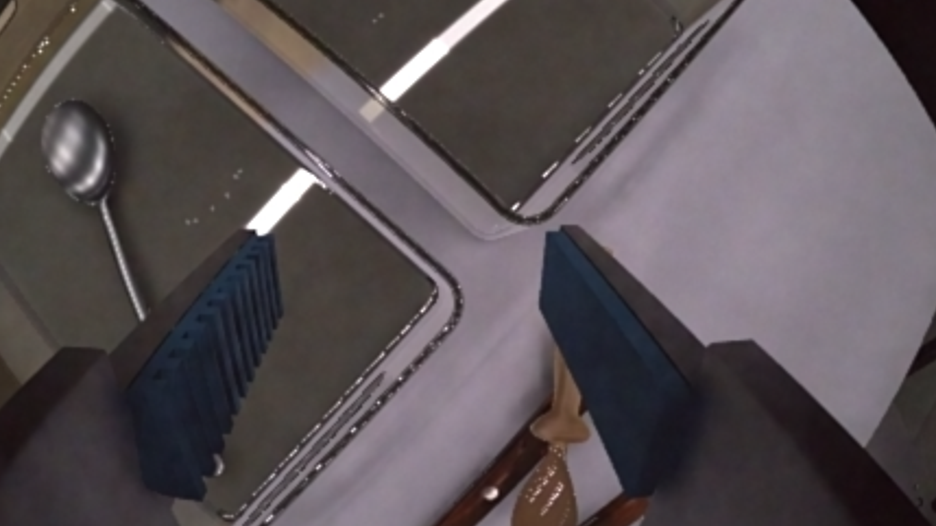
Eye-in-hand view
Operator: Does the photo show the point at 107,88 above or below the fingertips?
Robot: above
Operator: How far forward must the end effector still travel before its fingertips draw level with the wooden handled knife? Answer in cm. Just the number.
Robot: 4.7
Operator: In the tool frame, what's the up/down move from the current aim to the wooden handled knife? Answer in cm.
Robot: down: 14.7
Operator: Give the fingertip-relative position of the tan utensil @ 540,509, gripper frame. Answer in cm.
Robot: right: 5.1, then down: 12.6, then forward: 4.5
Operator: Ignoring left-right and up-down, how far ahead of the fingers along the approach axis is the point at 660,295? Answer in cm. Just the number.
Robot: 9.7
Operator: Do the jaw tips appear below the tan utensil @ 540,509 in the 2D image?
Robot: no
